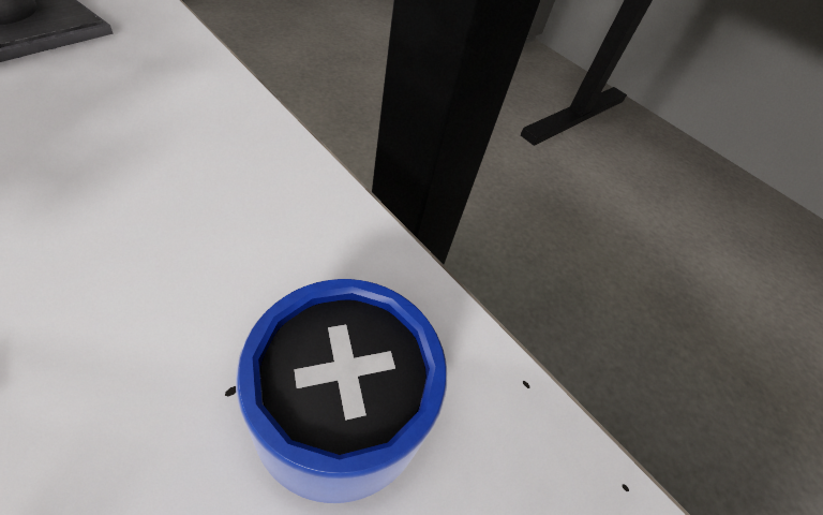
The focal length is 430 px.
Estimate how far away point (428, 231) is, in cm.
35.8
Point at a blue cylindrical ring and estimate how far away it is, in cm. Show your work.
Location: (379, 361)
Endpoints: (274, 478), (399, 294)
Size in pixels = sqrt((399 - 274)^2 + (478 - 294)^2) = 222 px
Actual size ≈ 6.6 cm
Distance = focal length * actual size / size in pixels = 430 * 6.6 / 222 = 12.8 cm
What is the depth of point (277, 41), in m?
1.73
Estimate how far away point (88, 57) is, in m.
0.26
